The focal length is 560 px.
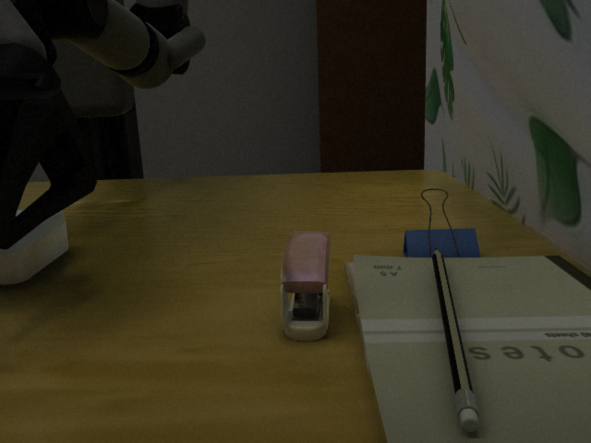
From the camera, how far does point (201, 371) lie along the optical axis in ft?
0.898

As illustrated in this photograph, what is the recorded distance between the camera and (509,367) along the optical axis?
25.6cm

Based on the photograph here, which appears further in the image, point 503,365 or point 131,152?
point 131,152

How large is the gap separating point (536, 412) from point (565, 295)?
0.129 metres

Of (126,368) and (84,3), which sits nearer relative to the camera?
(126,368)

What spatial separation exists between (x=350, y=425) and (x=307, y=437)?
0.063 ft

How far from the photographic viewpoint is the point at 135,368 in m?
0.279

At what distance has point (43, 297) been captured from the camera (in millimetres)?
373

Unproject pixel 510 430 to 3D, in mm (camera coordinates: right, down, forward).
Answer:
(82, 80, 213)

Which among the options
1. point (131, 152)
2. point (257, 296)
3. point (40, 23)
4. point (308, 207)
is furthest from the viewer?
point (131, 152)

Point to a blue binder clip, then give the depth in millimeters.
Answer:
(416,241), 412 millimeters

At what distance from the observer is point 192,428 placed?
23.0 cm

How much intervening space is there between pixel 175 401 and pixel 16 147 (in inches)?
6.33

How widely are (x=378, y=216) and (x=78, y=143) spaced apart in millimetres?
300

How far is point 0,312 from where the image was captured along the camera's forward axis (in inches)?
13.88

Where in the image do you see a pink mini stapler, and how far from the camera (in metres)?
(302, 282), 0.296 metres

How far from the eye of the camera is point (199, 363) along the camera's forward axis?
28.2cm

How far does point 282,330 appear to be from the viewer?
1.027 ft

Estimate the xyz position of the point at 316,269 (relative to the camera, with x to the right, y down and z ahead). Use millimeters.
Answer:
(11, 26, 298)

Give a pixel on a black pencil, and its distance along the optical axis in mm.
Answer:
(465,401), 216 mm
